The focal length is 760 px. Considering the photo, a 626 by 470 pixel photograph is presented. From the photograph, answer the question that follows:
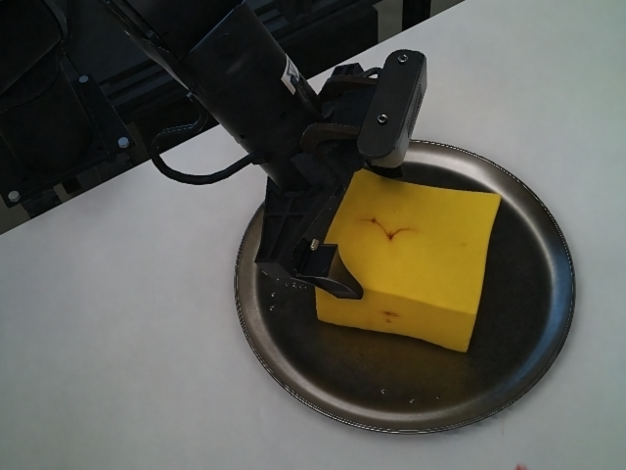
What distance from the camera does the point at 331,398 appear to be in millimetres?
553

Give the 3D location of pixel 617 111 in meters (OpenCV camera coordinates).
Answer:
(0.276, -0.112, 0.686)

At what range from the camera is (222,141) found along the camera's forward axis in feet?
2.299

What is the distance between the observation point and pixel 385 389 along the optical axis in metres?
0.556

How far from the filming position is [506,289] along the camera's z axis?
1.949 ft

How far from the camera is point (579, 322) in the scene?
0.576 meters

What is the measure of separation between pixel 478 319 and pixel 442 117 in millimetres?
209

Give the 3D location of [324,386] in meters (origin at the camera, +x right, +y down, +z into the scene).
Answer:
(0.008, 0.112, 0.560)

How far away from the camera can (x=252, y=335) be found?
576mm

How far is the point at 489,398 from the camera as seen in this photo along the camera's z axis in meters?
0.543

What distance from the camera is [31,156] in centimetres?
64.5

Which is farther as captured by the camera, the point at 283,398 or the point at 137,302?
the point at 137,302

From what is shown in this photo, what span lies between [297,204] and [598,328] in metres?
0.258

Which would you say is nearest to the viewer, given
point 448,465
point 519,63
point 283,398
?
point 448,465

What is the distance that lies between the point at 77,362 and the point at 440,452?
0.930ft

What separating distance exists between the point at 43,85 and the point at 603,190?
0.468m

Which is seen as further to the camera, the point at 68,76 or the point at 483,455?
the point at 68,76
